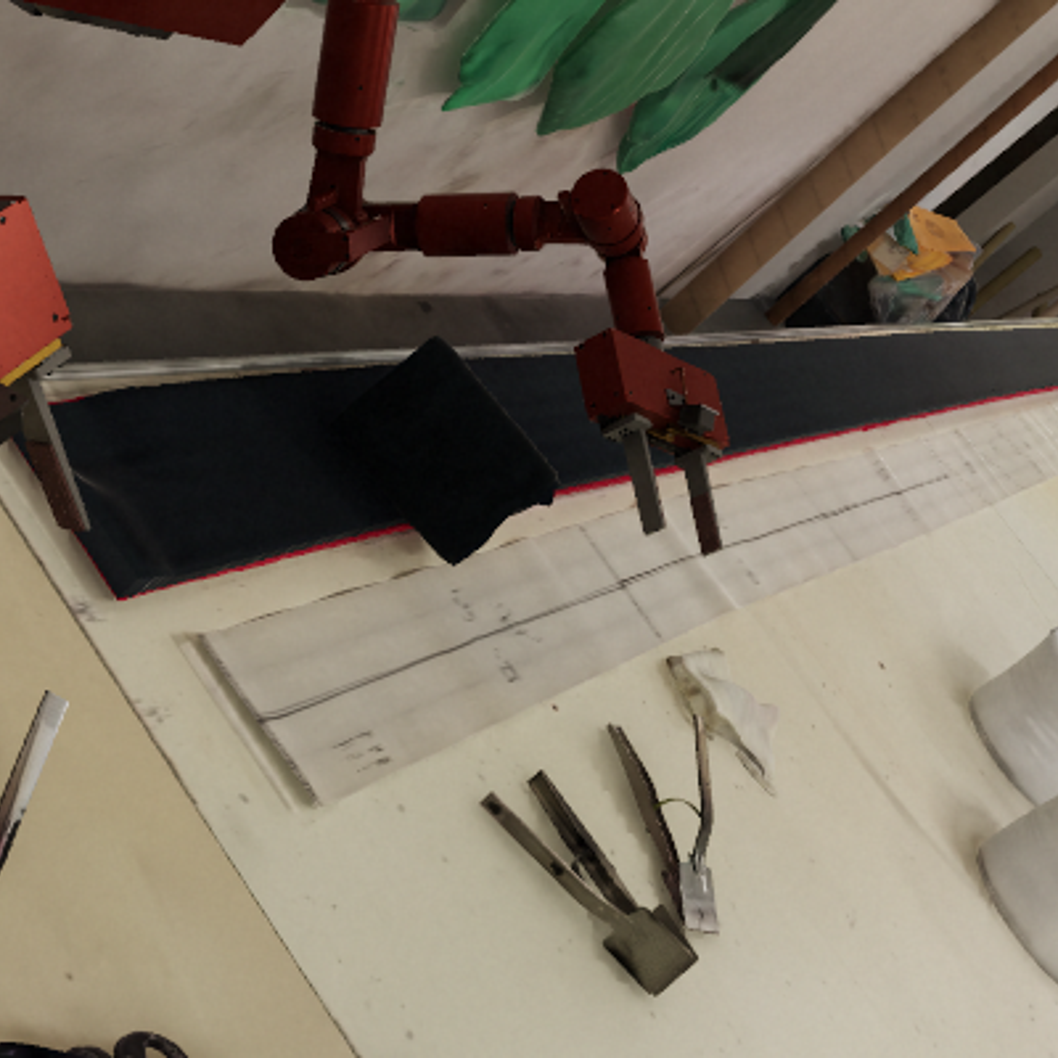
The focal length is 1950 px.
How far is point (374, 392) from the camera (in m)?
1.626
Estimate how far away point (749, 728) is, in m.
1.975
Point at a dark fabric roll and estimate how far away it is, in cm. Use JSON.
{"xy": [432, 416], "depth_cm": 162.5}
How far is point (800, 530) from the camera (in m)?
2.543
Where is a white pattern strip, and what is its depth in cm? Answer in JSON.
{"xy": [368, 699], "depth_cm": 152.9}
